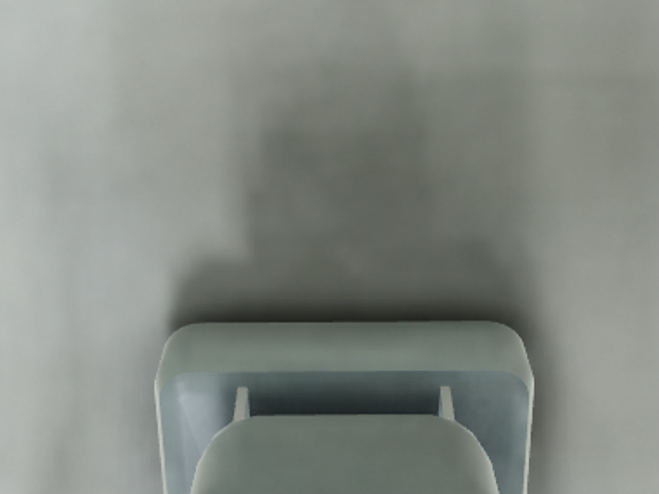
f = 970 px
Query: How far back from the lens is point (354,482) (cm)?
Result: roughly 7.2 cm
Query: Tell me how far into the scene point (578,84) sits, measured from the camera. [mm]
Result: roughly 84 mm
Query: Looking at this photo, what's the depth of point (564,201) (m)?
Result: roughly 0.089 m
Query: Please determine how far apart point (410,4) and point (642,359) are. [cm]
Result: roughly 4.3 cm
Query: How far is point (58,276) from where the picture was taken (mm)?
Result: roughly 93 mm
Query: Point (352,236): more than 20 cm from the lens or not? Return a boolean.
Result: false
